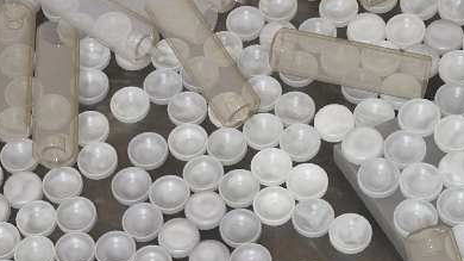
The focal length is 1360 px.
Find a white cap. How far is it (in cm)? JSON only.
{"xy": [278, 200], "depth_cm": 42.1}
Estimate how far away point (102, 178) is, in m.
0.432
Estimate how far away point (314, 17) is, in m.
0.456
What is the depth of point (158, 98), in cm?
44.4
